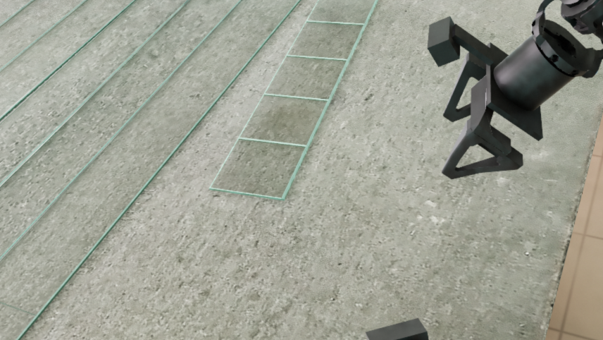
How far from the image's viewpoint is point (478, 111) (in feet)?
2.391

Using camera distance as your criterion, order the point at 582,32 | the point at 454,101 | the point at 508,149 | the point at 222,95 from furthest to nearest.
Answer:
1. the point at 222,95
2. the point at 454,101
3. the point at 508,149
4. the point at 582,32

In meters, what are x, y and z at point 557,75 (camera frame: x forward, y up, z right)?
(0.705, 0.088, 0.237)

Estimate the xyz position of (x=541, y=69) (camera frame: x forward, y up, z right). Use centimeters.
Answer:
(70.7, 9.3, 22.2)

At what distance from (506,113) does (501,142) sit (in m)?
0.028

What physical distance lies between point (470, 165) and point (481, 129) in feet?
0.216

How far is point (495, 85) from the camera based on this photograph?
0.735 m

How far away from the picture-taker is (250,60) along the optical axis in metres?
1.147

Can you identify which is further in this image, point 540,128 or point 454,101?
point 454,101

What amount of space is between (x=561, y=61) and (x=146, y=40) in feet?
2.414

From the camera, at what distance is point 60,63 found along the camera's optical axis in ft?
3.955

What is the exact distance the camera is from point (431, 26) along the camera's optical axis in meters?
0.743

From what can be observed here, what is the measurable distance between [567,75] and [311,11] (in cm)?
59.8

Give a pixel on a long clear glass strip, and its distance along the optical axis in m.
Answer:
[76,207], 0.941 m

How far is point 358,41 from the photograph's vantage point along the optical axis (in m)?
1.148

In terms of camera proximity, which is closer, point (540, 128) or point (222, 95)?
point (540, 128)

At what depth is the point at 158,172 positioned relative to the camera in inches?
38.40

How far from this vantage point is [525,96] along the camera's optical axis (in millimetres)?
728
